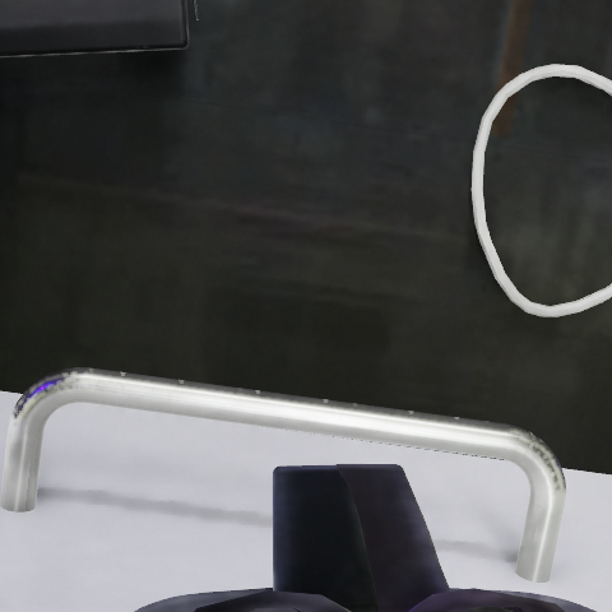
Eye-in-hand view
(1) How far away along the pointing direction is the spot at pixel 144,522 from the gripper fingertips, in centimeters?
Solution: 9.9 cm
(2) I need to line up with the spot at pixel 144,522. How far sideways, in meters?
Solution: 0.031 m to the left
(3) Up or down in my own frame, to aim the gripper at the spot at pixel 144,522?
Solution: down
